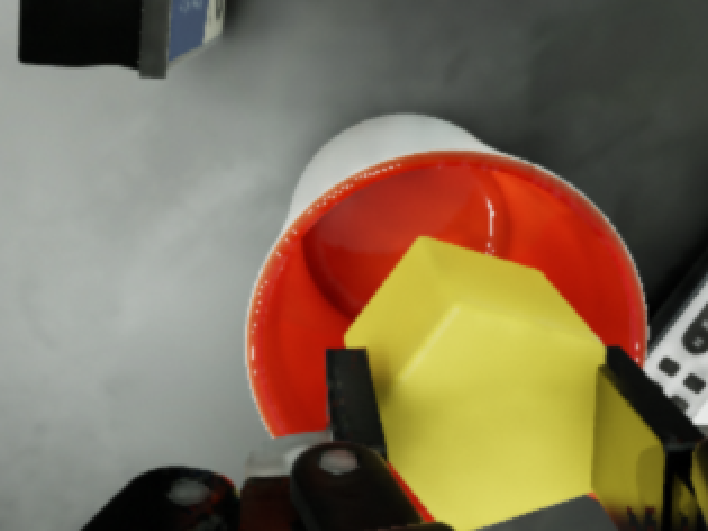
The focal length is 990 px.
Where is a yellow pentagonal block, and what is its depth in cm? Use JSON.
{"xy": [439, 370], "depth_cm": 15.7}
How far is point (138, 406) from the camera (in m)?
0.345
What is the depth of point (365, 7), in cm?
31.5
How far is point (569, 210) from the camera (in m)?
0.220
